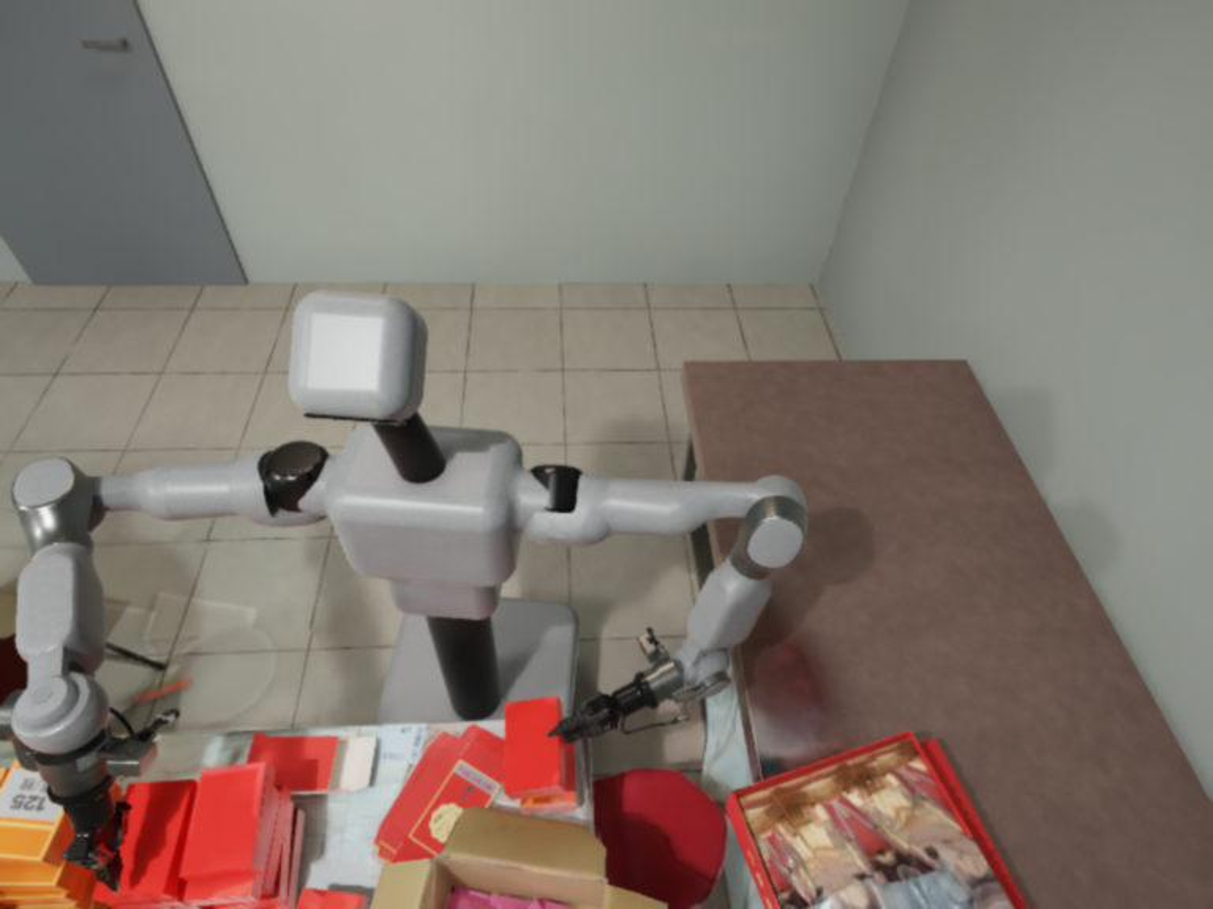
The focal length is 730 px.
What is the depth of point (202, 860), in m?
1.067
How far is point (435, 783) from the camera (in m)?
1.354
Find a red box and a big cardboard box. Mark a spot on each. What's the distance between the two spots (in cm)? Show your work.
Red box: pixel (528, 720), depth ≈ 129.5 cm
Big cardboard box: pixel (487, 840), depth ≈ 116.1 cm
Gap in the image plane ≈ 15.1 cm
Depth gap = 129.5 − 116.1 = 13.4 cm
Total distance = √(gap in the image plane² + depth gap²) = √(15.1² + 13.4²) = 20.2 cm
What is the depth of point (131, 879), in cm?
104.8
